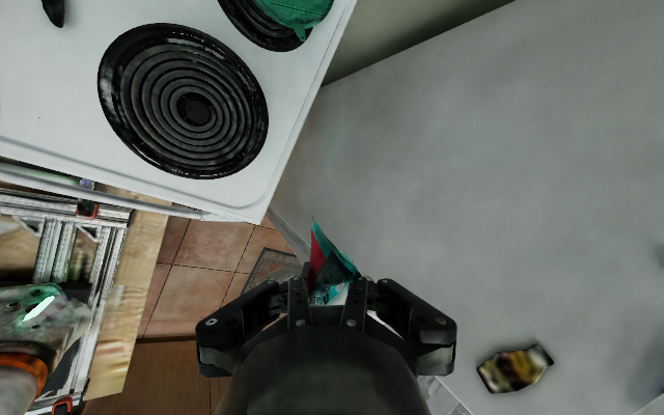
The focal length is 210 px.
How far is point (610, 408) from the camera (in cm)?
19.9
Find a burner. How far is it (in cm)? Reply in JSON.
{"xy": [200, 113], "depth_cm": 36.6}
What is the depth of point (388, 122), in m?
0.575
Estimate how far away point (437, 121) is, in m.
0.451
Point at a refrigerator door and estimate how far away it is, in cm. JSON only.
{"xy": [299, 252], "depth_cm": 72.3}
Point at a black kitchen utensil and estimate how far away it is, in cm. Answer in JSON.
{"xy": [56, 10], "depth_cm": 25.2}
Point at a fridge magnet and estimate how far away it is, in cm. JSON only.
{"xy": [499, 378], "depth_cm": 25.8}
